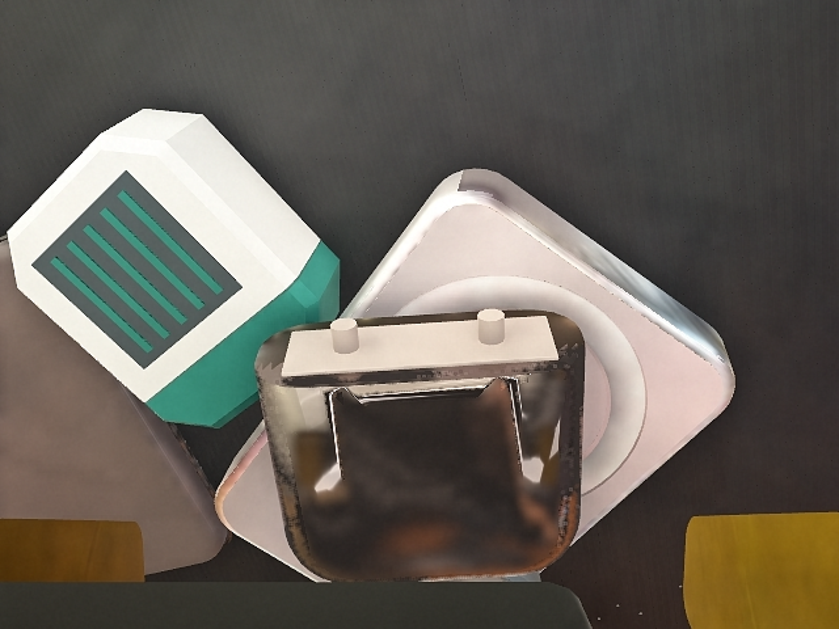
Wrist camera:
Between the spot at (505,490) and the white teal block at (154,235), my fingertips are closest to the spot at (505,490).
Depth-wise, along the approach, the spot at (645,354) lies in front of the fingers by three centimetres.
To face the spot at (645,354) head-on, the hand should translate four centimetres right and three centimetres up.
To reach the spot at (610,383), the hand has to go right.
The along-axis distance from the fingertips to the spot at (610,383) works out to four centimetres.
